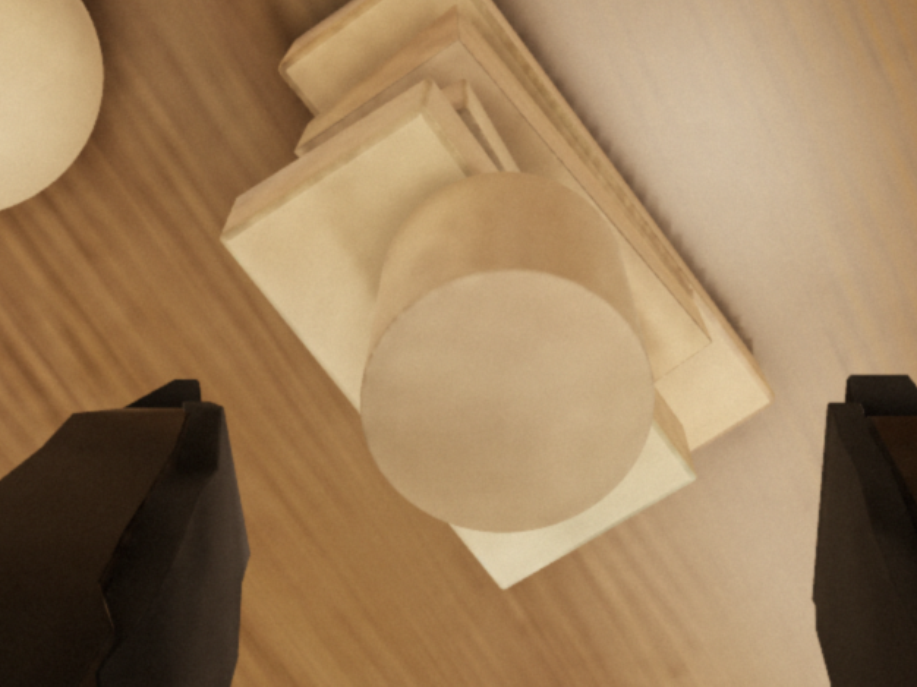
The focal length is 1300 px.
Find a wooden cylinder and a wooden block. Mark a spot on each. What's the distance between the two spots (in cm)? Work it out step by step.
Wooden cylinder: pixel (551, 425), depth ≈ 13.0 cm
Wooden block: pixel (320, 207), depth ≈ 15.2 cm
Difference in the image plane ≈ 3.5 cm
Depth difference = 15.2 - 13.0 = 2.2 cm
Straight-line distance = sqrt(difference in the image plane^2 + depth difference^2) = sqrt(3.5^2 + 2.2^2) = 4.1 cm
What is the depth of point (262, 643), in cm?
24.8
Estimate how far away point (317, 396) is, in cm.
22.8
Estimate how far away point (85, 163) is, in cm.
21.1
